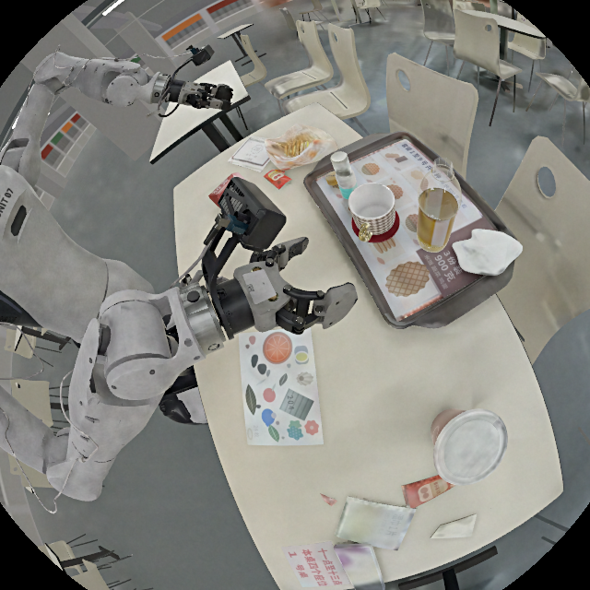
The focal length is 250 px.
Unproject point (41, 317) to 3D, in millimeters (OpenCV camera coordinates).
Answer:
(-508, 45, 309)

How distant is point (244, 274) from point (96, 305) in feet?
1.397

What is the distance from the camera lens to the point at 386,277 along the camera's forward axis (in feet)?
1.296

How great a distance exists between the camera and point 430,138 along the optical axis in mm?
596

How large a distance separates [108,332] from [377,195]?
1.481ft

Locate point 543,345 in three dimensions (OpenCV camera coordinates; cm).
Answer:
(74.8, 15.1, 46.9)

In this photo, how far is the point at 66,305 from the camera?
1.182 feet

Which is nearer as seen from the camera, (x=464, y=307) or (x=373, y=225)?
(x=464, y=307)

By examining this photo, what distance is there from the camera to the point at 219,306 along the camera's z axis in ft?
0.747

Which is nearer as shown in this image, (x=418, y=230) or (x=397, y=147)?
(x=418, y=230)

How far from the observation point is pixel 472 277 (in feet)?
1.106

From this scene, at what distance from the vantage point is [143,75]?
323mm

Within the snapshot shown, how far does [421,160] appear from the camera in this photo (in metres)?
0.437

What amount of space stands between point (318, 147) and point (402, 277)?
342 millimetres

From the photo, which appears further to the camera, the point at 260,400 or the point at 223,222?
the point at 260,400

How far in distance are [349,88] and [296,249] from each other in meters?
1.428

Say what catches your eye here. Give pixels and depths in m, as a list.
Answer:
- colourful sticker sheet [278,376]: 0.416 m
- dark tray [469,294]: 0.319 m
- clear tea bottle [445,188]: 0.237 m
- white patterned cup [380,209]: 0.427 m
- chair [343,94]: 1.123 m

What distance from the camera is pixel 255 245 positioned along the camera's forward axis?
0.615 ft
